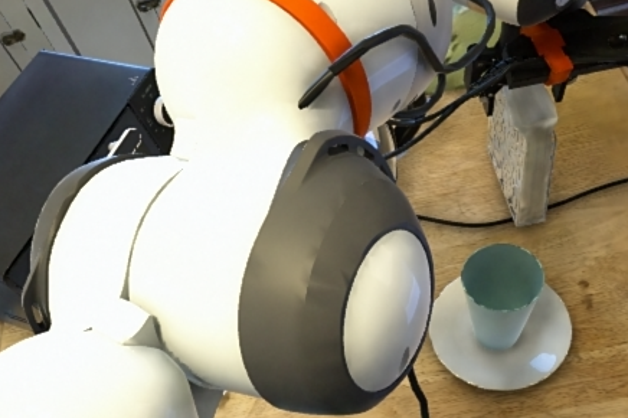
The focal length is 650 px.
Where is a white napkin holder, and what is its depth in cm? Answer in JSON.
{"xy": [516, 140], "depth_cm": 79.8}
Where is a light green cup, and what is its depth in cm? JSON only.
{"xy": [496, 270], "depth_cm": 76.5}
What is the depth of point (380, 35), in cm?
28.6
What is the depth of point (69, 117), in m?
0.857
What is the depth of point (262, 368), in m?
0.250
